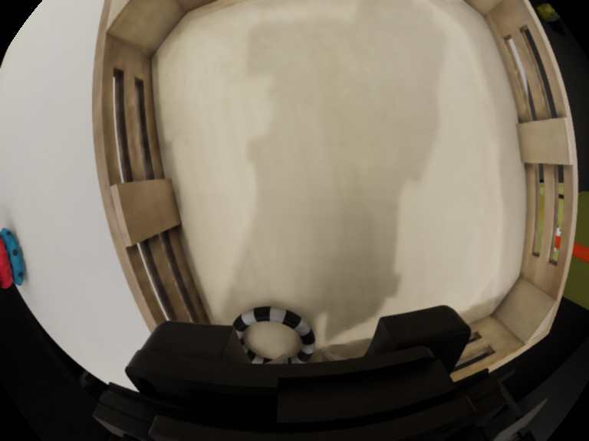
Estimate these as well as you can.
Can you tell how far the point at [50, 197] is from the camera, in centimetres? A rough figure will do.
15 centimetres
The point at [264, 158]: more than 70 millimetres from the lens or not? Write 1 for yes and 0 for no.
1
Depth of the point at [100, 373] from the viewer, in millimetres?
203 millimetres
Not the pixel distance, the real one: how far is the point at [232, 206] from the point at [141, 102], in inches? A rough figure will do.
4 inches
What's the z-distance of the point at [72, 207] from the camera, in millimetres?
147 millimetres
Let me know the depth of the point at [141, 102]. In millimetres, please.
112 millimetres
